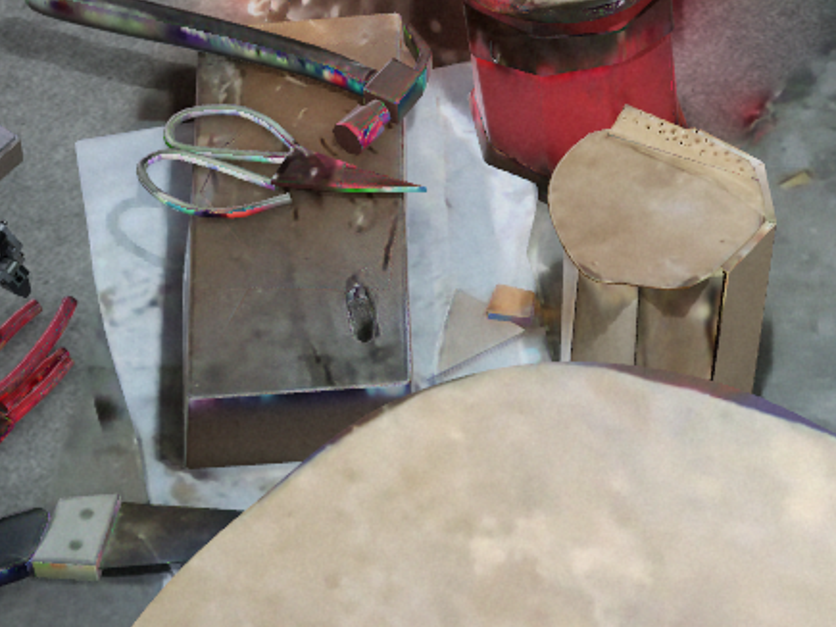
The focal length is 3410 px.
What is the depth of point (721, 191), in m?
2.526
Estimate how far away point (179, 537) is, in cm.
257.2
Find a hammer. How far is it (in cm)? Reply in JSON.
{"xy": [356, 129], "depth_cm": 270.6}
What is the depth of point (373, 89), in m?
2.739
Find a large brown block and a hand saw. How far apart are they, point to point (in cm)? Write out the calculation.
Large brown block: at (270, 374), depth ≈ 257.1 cm
Hand saw: at (162, 529), depth ≈ 257.7 cm
Difference across the image ≈ 14.4 cm
Depth difference = 257.7 - 257.1 = 0.6 cm
Distance = √(difference across the image² + depth difference²) = √(14.4² + 0.6²) = 14.4 cm
